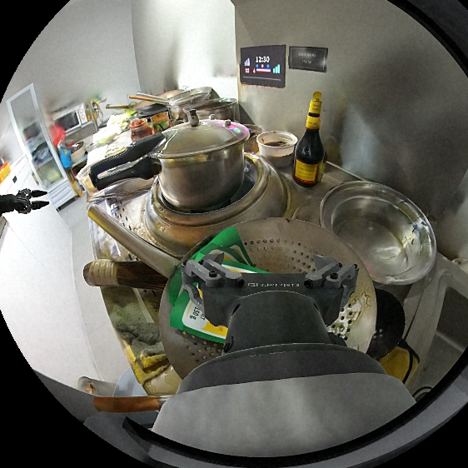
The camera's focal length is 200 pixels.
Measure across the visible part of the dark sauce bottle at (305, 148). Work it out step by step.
Physical size: about 8.5 cm
Endpoints: (295, 147), (324, 152)
Apparent size = sqrt((324 - 295)^2 + (152 - 147)^2) = 29 px
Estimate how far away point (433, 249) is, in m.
0.319
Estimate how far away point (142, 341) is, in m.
0.221
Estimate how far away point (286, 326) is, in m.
0.060
